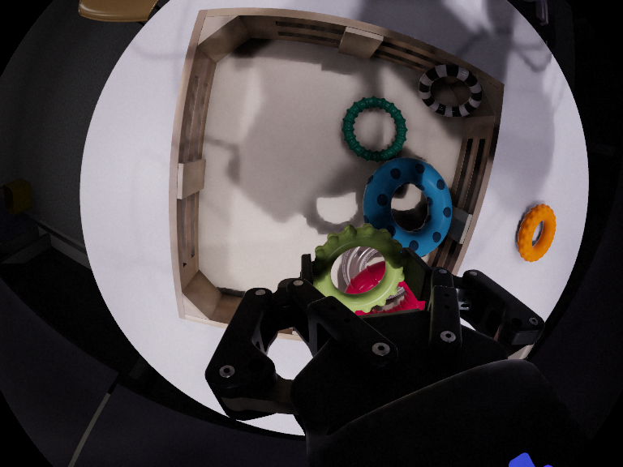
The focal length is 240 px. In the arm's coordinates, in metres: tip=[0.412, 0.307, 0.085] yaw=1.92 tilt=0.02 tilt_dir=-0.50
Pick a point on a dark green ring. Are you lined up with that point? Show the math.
Dark green ring: at (354, 145)
Where the gripper would land: (341, 225)
Error right in the picture: about 0.011 m
Error up in the picture: about 0.079 m
Picture right, in the arm's axes = (cos(yaw), sin(yaw)) = (cos(1.92), sin(1.92)) = (-0.342, 0.940)
Picture up, in the arm's axes = (-sin(yaw), cos(yaw)) = (-0.940, -0.342)
Move = error right * picture right + error up * picture up = 0.011 * (-0.342, 0.940) + 0.079 * (-0.940, -0.342) = (-0.078, -0.017) m
New position = tip + move = (0.412, 0.307) + (-0.078, -0.017) = (0.334, 0.290) m
Length of the move = sqrt((-0.078)^2 + (-0.017)^2) = 0.080 m
Lined up (within 0.02 m)? 0.080 >= 0.02, so no
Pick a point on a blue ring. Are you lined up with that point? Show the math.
Blue ring: at (434, 226)
Where the gripper would land: (341, 225)
Error right in the picture: about 0.083 m
Error up in the picture: about 0.009 m
Picture right, in the arm's axes = (cos(yaw), sin(yaw)) = (cos(1.92), sin(1.92)) = (-0.342, 0.940)
Picture up, in the arm's axes = (-sin(yaw), cos(yaw)) = (-0.940, -0.342)
Move = error right * picture right + error up * picture up = 0.083 * (-0.342, 0.940) + 0.009 * (-0.940, -0.342) = (-0.037, 0.075) m
New position = tip + move = (0.412, 0.307) + (-0.037, 0.075) = (0.375, 0.382) m
Length of the move = sqrt((-0.037)^2 + 0.075^2) = 0.084 m
Lined up (within 0.02 m)? 0.084 >= 0.02, so no
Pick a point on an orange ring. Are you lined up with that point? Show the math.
Orange ring: at (547, 229)
Where the gripper would land: (341, 225)
Error right in the picture: about 0.320 m
Error up in the picture: about -0.010 m
Picture right, in the arm's axes = (cos(yaw), sin(yaw)) = (cos(1.92), sin(1.92)) = (-0.342, 0.940)
Picture up, in the arm's axes = (-sin(yaw), cos(yaw)) = (-0.940, -0.342)
Move = error right * picture right + error up * picture up = 0.320 * (-0.342, 0.940) + (-0.010) * (-0.940, -0.342) = (-0.100, 0.304) m
New position = tip + move = (0.412, 0.307) + (-0.100, 0.304) = (0.312, 0.611) m
Length of the move = sqrt((-0.100)^2 + 0.304^2) = 0.320 m
Lined up (within 0.02 m)? 0.320 >= 0.02, so no
